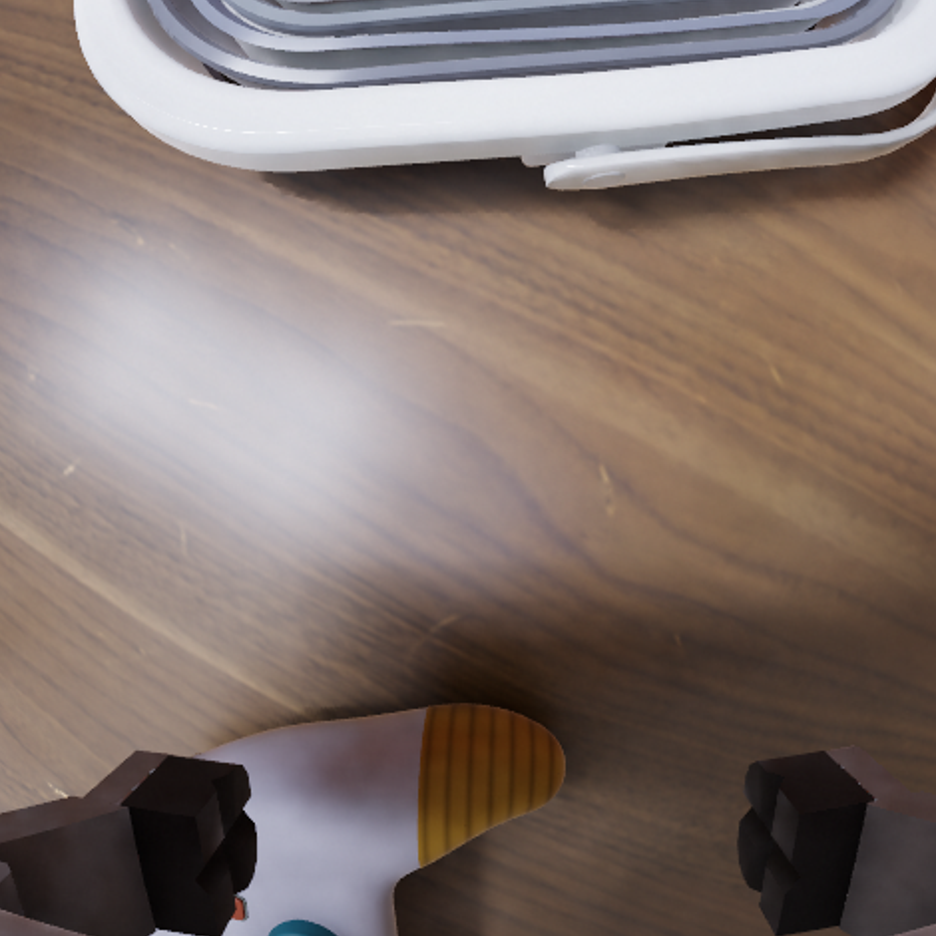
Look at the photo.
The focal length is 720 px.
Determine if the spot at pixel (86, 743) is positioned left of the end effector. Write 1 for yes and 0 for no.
1

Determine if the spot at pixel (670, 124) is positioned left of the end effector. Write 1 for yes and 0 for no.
0

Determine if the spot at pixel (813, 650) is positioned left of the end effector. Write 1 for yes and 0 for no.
0

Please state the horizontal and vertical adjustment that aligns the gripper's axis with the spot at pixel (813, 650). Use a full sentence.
The in-plane displacement from the gripper axis to the spot at pixel (813, 650) amounts to 3.4 inches right and 0.4 inches down.

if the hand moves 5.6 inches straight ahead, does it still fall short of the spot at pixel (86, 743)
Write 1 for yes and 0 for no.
0

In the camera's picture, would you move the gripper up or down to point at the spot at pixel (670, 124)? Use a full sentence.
Seen from the hand camera, aiming at the spot at pixel (670, 124) calls for a shift up.

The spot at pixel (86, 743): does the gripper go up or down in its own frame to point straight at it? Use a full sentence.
To aim directly at the spot at pixel (86, 743), the end effector must shift, in its own frame, down.

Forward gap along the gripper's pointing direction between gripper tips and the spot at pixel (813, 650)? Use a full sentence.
The axial distance from the jaws to the spot at pixel (813, 650) is 3.7 inches.

